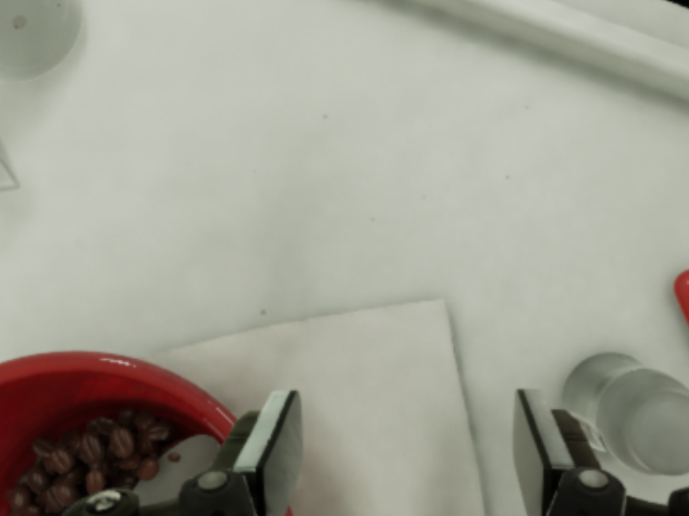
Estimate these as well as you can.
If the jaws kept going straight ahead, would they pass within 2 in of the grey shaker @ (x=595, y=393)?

no

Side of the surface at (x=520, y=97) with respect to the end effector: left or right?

right

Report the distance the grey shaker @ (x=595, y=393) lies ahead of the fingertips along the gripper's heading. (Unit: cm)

7.5

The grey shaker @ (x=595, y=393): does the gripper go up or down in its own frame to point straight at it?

down

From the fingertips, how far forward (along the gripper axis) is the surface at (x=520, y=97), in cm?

14.8

